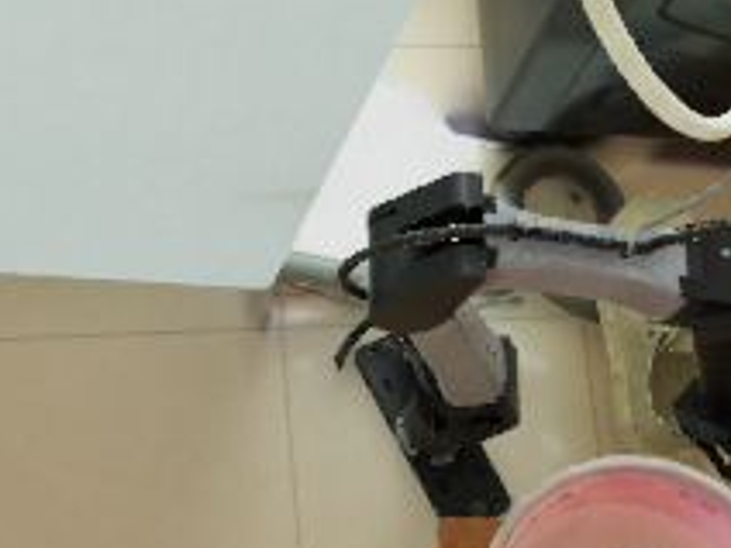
Q: What distance separates point (5, 218) from the camera?
a) 1.4 m b) 2.2 m c) 3.3 m
A: b)
Q: What distance separates point (205, 170) from the camera?
a) 3.0 m b) 6.1 m c) 2.1 m d) 4.3 m
A: c)
Q: Depth of point (215, 146) from the viewer?
a) 2.1 m b) 1.0 m
A: a)
Q: Camera distance of point (712, 74)?
a) 5.0 m b) 2.3 m c) 1.1 m d) 10.8 m
A: b)
Q: What's the range from the camera to point (656, 418)?
a) 1.5 m b) 2.3 m c) 5.4 m d) 3.5 m
A: b)
